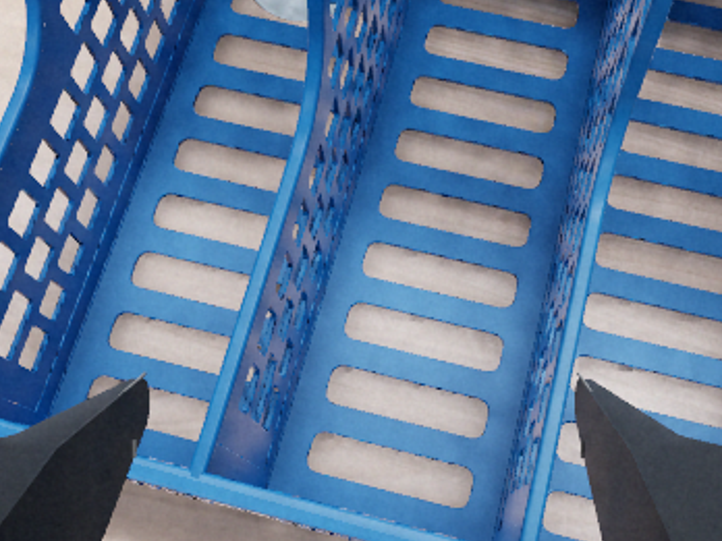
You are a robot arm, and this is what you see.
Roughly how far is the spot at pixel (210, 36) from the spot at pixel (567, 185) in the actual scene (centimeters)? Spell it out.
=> fifteen centimetres
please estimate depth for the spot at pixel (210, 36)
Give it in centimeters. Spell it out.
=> thirty-five centimetres
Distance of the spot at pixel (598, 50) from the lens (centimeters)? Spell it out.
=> thirty-four centimetres
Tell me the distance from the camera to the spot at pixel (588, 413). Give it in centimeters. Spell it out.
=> twelve centimetres
